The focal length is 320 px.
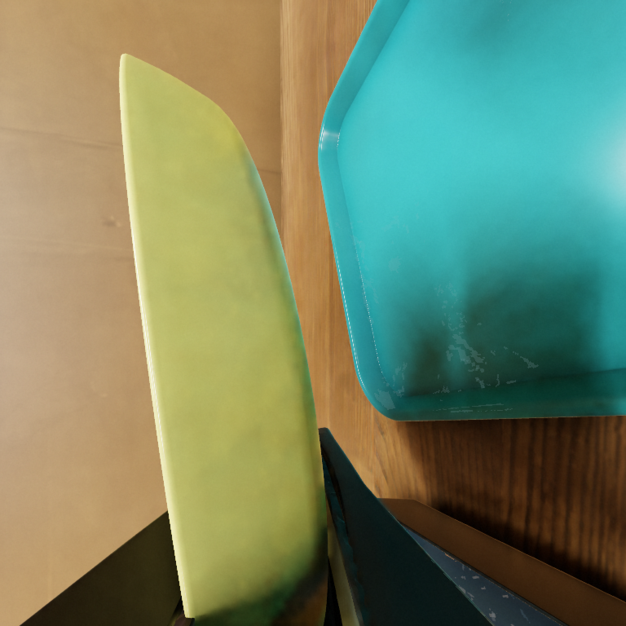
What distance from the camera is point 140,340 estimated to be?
1.434 feet

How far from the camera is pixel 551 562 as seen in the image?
0.157 metres

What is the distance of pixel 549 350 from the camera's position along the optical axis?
15.2 centimetres

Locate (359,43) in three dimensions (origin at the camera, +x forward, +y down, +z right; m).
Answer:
(0.266, -0.221, 0.038)

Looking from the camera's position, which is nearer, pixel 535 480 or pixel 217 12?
pixel 535 480

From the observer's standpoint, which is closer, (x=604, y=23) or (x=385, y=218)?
(x=604, y=23)

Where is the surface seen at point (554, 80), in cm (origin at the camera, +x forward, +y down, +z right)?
(14.8, -10.6, 11.0)

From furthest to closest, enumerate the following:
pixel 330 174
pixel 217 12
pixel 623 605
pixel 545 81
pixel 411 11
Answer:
pixel 217 12
pixel 330 174
pixel 411 11
pixel 545 81
pixel 623 605

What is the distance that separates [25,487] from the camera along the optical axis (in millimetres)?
393

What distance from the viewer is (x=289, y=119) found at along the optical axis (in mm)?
468

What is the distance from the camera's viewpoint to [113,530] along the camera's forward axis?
43.3cm

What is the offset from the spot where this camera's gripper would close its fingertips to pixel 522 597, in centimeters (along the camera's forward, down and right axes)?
(3.2, 7.1, 8.7)

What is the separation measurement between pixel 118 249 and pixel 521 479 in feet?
1.552

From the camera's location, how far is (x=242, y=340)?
4.1 centimetres

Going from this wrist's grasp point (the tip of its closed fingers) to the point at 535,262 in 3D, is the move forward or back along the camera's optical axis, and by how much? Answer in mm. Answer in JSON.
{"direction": "forward", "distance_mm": 65}

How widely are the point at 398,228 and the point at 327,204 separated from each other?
0.329ft

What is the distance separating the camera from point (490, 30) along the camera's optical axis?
177 mm

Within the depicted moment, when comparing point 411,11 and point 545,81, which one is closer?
point 545,81

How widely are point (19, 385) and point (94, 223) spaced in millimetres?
214

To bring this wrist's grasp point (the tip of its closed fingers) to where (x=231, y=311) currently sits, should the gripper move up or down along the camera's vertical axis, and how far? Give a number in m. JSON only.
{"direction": "up", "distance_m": 0.038}

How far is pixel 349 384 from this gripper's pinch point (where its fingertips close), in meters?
0.243

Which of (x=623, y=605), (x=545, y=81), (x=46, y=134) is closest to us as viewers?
(x=623, y=605)

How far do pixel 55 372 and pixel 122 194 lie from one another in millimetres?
238

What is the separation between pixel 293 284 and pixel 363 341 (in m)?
0.207

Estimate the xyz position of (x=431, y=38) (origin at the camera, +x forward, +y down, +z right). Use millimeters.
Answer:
(215, -182, 79)

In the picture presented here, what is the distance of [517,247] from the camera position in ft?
0.543

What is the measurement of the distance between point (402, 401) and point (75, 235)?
42.7cm
